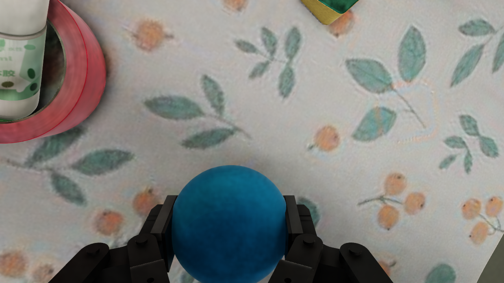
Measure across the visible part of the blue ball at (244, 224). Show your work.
Actual size ≈ 5.4 cm
Edge pixels: (171, 224), (285, 224)
Size in pixels = 285 - 171 = 114 px
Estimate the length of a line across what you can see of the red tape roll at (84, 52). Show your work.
Actual size ≈ 8.2 cm
Edge pixels: (38, 138), (86, 23)
Size in pixels = sqrt((86 - 38)^2 + (138 - 23)^2) = 125 px
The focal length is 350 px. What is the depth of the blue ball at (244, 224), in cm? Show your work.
Distance = focal length * actual size / size in pixels = 350 * 5.4 / 114 = 16.6 cm
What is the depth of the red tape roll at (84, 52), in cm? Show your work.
Distance = focal length * actual size / size in pixels = 350 * 8.2 / 125 = 23.0 cm
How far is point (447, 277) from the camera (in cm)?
32.3
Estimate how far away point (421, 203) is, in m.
0.314
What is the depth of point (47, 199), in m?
0.261
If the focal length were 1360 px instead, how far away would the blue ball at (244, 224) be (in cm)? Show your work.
Distance = focal length * actual size / size in pixels = 1360 * 5.4 / 114 = 64.4 cm
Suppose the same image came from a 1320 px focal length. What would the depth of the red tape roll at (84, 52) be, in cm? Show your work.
Distance = focal length * actual size / size in pixels = 1320 * 8.2 / 125 = 86.6 cm
